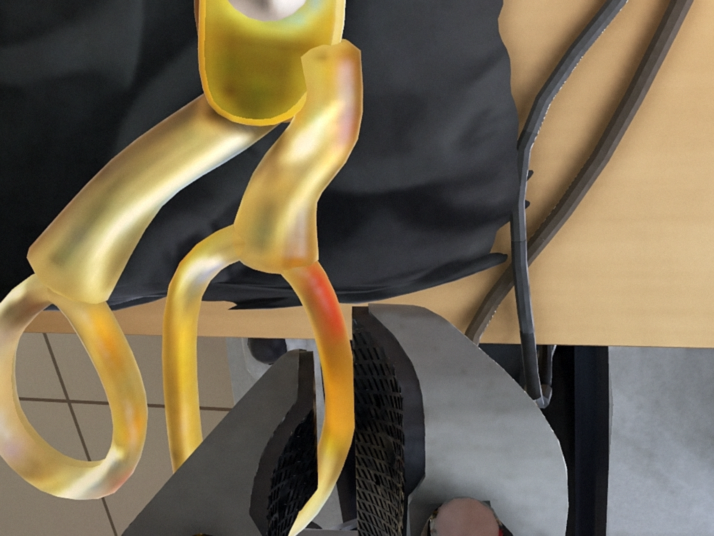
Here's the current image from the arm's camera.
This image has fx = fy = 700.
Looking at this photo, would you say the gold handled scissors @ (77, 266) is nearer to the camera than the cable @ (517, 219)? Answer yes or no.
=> yes
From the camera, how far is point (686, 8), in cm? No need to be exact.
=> 21 centimeters
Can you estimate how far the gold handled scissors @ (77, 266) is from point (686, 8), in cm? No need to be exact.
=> 19 centimeters
